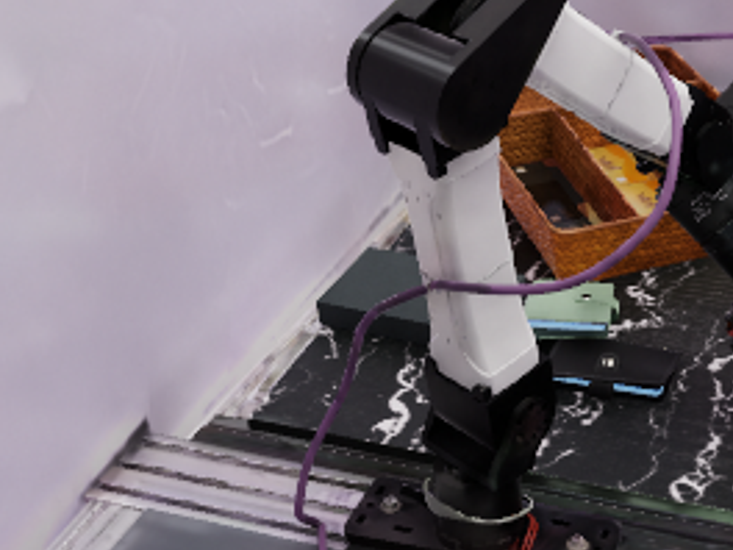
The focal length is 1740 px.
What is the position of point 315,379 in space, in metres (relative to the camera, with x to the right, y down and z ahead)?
(-0.043, 0.089, 1.496)

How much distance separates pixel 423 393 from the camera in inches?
57.56

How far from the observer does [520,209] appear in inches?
65.26

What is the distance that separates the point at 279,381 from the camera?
58.95 inches

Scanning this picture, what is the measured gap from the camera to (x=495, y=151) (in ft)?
3.64

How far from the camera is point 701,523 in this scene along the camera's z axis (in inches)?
51.18

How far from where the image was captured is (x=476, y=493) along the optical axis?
4.053ft

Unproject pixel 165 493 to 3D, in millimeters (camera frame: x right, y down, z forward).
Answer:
(-157, 171, 1388)

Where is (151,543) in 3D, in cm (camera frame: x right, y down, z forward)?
(-16.1, 20.2, 133.2)

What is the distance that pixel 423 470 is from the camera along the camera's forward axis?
4.545 ft

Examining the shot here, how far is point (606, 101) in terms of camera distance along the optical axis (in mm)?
1168

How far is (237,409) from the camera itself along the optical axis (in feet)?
5.00
